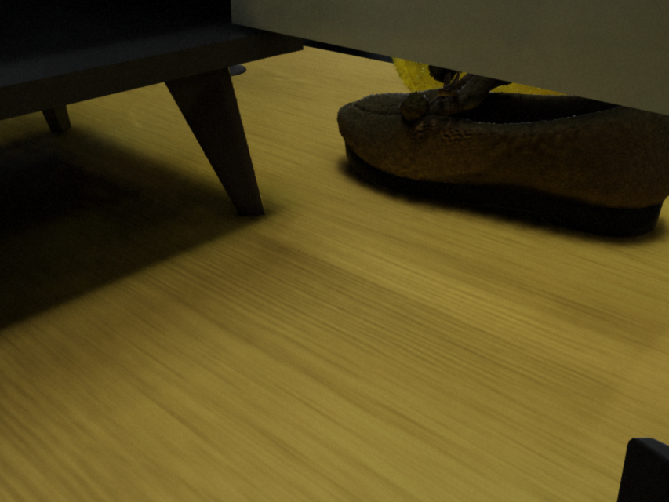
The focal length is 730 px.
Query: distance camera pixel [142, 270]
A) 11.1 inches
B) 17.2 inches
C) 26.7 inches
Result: B) 17.2 inches
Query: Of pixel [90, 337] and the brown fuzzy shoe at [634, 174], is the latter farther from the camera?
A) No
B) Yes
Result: B) Yes
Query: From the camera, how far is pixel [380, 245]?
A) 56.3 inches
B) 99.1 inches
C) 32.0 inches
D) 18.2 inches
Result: D) 18.2 inches
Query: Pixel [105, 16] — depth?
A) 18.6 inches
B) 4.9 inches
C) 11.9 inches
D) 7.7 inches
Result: A) 18.6 inches
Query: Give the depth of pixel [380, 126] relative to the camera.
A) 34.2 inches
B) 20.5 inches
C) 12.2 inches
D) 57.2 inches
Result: B) 20.5 inches
